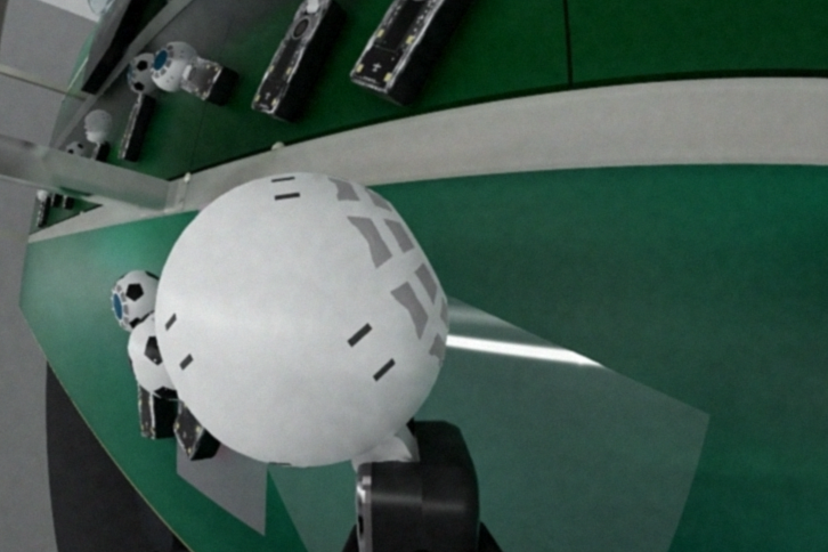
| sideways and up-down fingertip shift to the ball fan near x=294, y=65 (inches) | left by 3, up by 5 |
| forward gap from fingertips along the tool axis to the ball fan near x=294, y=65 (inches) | 11 |
